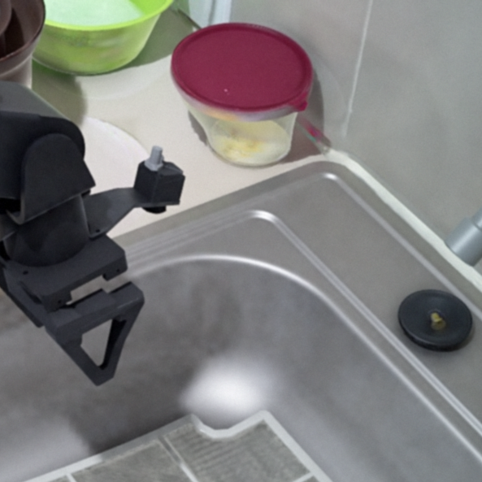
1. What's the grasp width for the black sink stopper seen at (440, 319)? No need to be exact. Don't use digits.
Six centimetres
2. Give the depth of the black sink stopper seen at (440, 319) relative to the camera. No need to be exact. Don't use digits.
One hundred twenty-three centimetres
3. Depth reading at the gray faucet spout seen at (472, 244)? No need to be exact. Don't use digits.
Ninety-five centimetres
